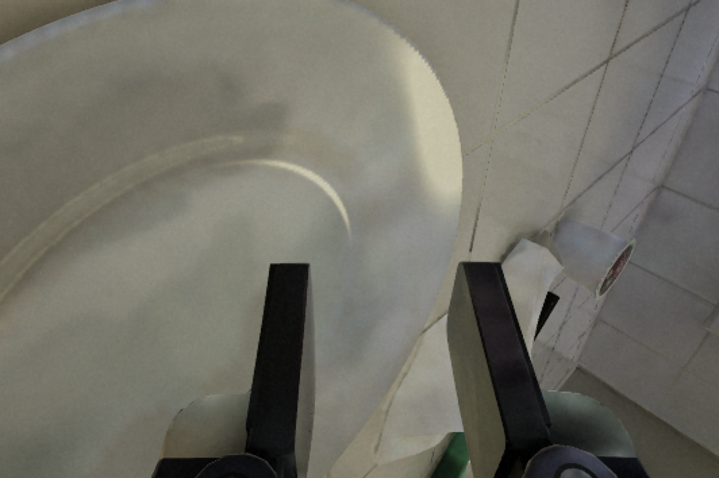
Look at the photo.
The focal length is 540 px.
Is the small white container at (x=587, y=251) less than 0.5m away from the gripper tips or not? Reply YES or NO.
YES
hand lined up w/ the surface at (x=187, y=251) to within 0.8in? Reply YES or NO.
NO
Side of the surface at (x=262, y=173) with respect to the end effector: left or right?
Left
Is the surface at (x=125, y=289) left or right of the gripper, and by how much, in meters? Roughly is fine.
Left by 0.06m
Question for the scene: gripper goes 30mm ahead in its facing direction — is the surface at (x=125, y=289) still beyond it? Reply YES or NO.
NO
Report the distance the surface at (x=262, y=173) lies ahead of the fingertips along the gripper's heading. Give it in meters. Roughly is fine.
Roughly 0.05m
